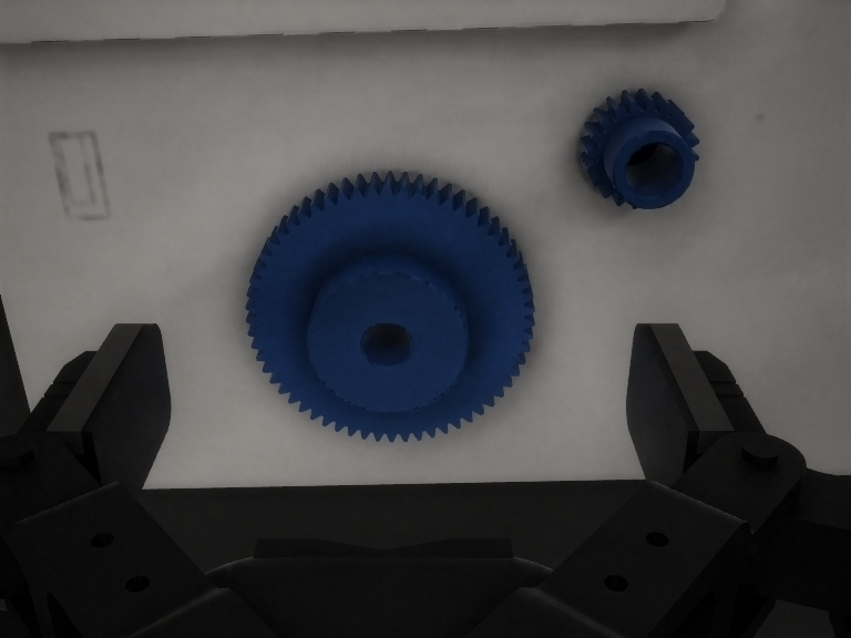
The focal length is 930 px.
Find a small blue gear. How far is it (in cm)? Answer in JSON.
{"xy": [642, 122], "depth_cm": 17.8}
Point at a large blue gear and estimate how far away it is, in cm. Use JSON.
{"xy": [478, 289], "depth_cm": 19.8}
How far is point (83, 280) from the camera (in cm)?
20.9
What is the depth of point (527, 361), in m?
0.217
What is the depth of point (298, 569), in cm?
10.7
